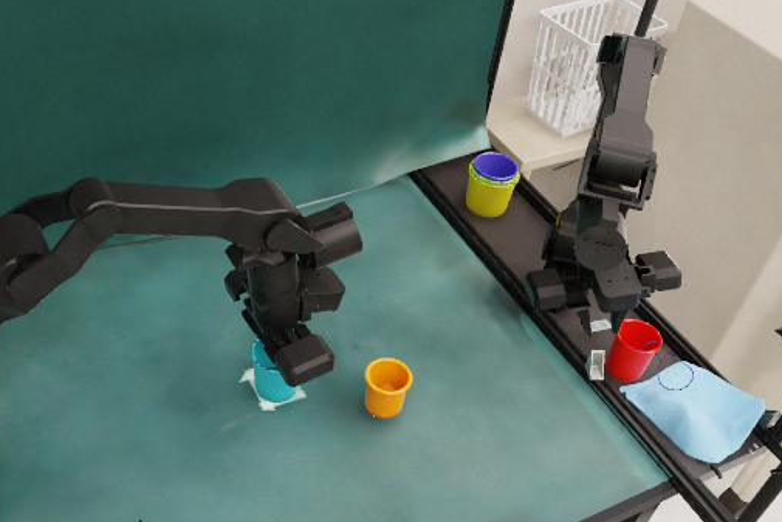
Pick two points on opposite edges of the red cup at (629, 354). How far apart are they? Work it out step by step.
Actual span ≈ 8.8 cm
Endpoints: (617, 379), (647, 323)
Apparent span = sqrt((647 - 617)^2 + (379 - 323)^2) = 64 px
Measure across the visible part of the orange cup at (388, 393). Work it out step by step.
Actual span ≈ 7.6 cm
Endpoints: (388, 358), (388, 417)
Apparent span = 417 - 358 = 59 px
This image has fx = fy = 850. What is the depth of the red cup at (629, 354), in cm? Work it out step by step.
Depth = focal length * actual span / apparent span = 850 * 8.8 / 64 = 116.9 cm
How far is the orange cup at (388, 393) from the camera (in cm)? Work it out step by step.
Depth = focal length * actual span / apparent span = 850 * 7.6 / 59 = 109.5 cm
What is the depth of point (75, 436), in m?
1.03
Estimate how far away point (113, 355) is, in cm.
112.6
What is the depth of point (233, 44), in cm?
120.1
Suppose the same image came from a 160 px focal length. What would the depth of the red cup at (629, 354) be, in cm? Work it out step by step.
Depth = focal length * actual span / apparent span = 160 * 8.8 / 64 = 22.0 cm
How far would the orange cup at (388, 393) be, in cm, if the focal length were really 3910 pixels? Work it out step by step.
Depth = focal length * actual span / apparent span = 3910 * 7.6 / 59 = 503.7 cm
